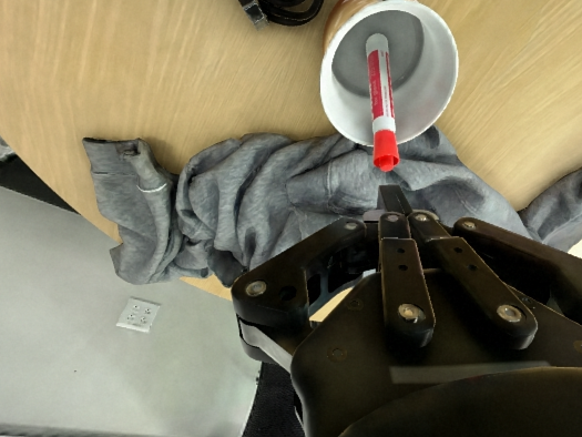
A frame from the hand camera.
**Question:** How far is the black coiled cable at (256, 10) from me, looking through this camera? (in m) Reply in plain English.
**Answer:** The distance between the lens and the black coiled cable at (256, 10) is 0.232 m.

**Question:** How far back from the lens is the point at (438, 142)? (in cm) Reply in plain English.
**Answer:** The range from the camera to the point at (438, 142) is 25.9 cm.

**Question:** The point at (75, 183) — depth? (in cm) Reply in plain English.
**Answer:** Relative to the camera, the point at (75, 183) sits at a depth of 41.5 cm.

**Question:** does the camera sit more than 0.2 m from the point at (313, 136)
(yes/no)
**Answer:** Yes.

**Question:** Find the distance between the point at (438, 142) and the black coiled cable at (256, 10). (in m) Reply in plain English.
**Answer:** The Euclidean distance from the point at (438, 142) to the black coiled cable at (256, 10) measures 0.189 m.

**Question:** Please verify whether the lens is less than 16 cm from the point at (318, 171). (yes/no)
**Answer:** No.

